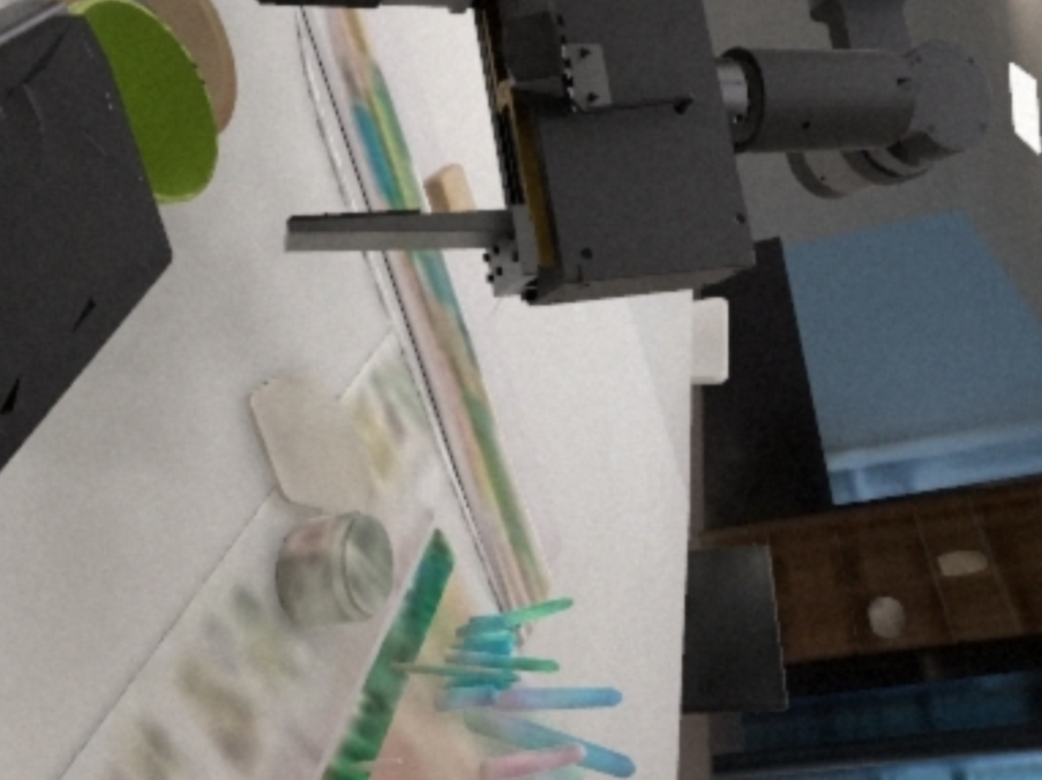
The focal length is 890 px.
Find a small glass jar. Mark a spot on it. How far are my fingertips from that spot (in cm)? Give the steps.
Where the fingertips would meet: pixel (629, 136), depth ≈ 7.8 cm
Small glass jar: pixel (328, 560), depth ≈ 43.2 cm
Ahead = object depth − fingertip depth = 43.2 − 7.8 = 35.4 cm
Right of the fingertips ≈ -14.2 cm
Down from the fingertips ≈ 14.6 cm
Total distance = √(ahead² + right² + down²) = √(35.4² + (-14.2)² + 14.6²) = 40.8 cm
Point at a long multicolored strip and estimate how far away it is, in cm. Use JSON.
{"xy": [440, 334], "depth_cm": 68.5}
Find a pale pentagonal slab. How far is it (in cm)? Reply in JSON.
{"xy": [334, 456], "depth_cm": 50.3}
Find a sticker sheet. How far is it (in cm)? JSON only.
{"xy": [225, 688], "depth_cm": 39.0}
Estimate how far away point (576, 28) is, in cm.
34.3
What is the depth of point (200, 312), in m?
0.43
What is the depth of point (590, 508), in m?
1.02
